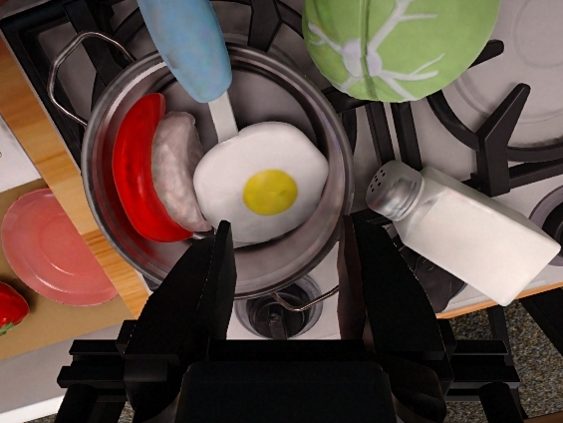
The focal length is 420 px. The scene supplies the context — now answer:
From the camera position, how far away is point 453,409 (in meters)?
1.05

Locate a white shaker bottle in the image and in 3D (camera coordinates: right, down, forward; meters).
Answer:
[494, 263], at (0.088, 0.022, 0.172)

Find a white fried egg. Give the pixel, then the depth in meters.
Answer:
[242,177], 0.159 meters

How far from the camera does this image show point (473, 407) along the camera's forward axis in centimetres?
104.9

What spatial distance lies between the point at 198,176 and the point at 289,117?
4.3 cm

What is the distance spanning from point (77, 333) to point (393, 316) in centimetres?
34.6

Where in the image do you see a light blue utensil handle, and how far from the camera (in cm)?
(192, 20), 11.0 cm

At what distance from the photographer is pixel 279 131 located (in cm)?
15.0

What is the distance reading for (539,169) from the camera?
7.52 inches

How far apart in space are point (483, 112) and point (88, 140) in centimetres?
16.3

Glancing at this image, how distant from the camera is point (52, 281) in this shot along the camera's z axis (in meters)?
0.33

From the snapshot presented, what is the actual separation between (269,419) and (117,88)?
116 millimetres

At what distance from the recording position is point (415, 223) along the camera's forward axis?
16.9 centimetres

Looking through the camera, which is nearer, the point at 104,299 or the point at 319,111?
the point at 319,111

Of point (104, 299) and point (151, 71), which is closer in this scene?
point (151, 71)

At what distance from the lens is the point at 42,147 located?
8.16 inches

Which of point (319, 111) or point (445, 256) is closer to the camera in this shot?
point (319, 111)

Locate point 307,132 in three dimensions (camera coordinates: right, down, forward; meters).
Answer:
(0.011, -0.032, 0.170)

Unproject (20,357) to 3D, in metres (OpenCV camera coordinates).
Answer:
(-0.226, 0.126, 0.366)

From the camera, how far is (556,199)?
0.673 ft
